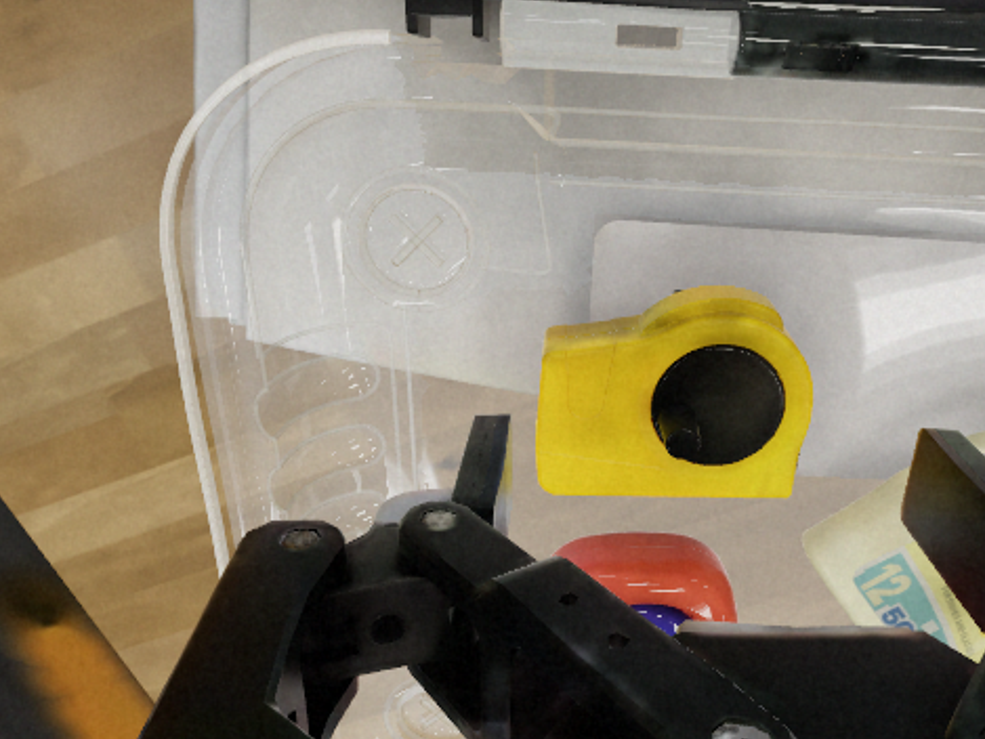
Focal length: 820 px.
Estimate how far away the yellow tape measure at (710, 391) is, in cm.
18.4
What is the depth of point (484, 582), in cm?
10.3
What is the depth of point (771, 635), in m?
0.101
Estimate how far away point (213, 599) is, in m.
0.099
